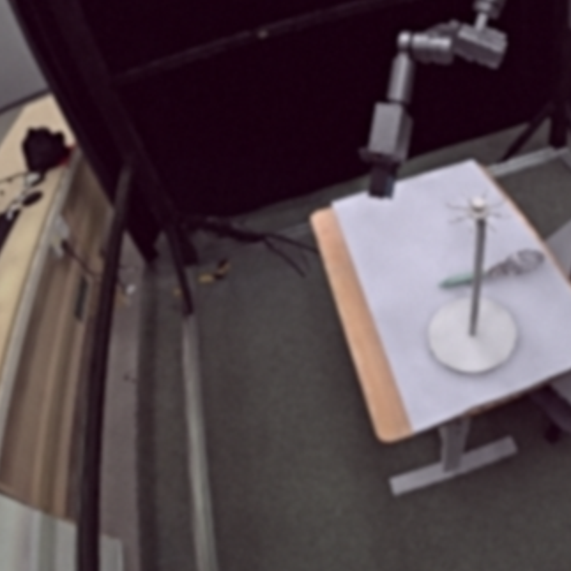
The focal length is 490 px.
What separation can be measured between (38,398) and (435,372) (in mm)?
1205

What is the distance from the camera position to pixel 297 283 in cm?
220.1

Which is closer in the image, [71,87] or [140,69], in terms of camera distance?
[140,69]

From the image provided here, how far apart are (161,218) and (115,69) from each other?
28.14 inches

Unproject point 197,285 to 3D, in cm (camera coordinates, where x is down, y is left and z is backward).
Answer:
(0.5, 42.6, -232.7)

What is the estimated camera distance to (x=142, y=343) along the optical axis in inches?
86.30

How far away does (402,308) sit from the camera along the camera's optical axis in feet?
3.95

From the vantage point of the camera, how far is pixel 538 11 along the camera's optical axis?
195.6cm

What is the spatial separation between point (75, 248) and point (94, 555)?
4.534ft

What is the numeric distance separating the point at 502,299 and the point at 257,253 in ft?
4.75

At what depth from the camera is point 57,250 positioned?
5.670ft

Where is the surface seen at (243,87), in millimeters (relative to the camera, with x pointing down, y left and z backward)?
(-882, 196, -2039)

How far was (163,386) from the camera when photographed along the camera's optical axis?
2012 mm

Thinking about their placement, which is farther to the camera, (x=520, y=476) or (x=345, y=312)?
(x=520, y=476)

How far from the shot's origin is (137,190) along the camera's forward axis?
2439 mm

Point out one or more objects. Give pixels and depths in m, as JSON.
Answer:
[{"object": "white stand", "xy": [483, 340], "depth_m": 1.068}]

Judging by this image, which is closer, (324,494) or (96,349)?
(96,349)

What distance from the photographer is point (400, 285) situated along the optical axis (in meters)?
1.25
